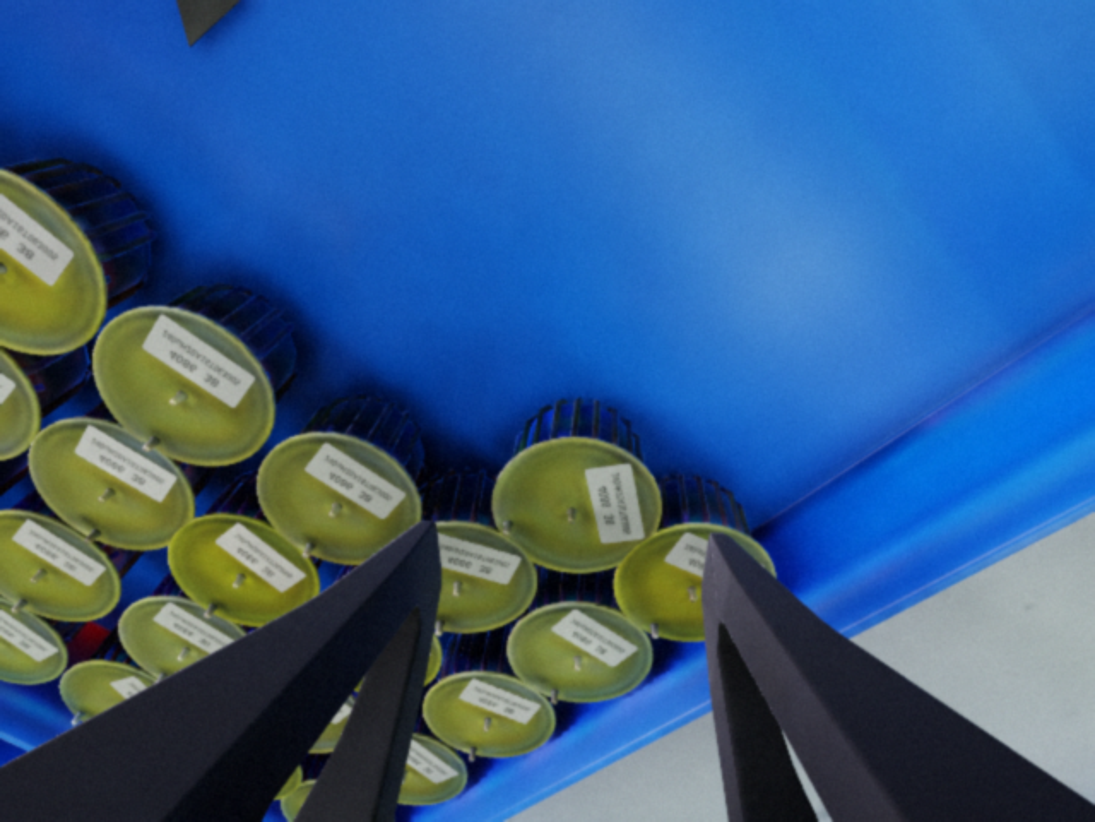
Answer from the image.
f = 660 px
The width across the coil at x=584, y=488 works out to 1.3 in.
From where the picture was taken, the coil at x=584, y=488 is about 5.4 in away.
